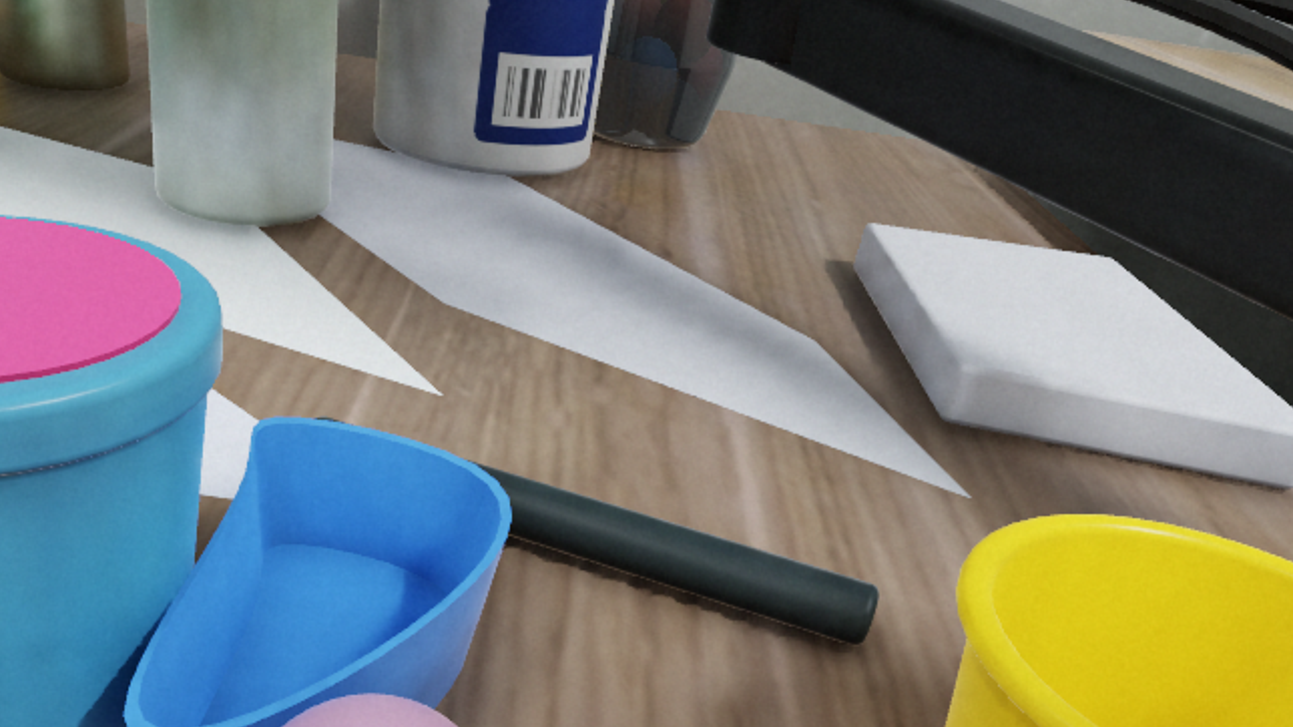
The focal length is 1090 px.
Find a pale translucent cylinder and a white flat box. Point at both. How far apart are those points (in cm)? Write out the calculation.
Pale translucent cylinder: pixel (225, 103), depth ≈ 38.3 cm
White flat box: pixel (1113, 374), depth ≈ 33.9 cm
Offset in the image plane ≈ 30.3 cm
Depth offset = 38.3 − 33.9 = 4.4 cm
Straight-line distance = √(offset in the image plane² + depth offset²) = √(30.3² + 4.4²) = 30.6 cm
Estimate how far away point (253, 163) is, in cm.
39.5
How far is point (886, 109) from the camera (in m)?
0.323
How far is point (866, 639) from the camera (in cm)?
24.0
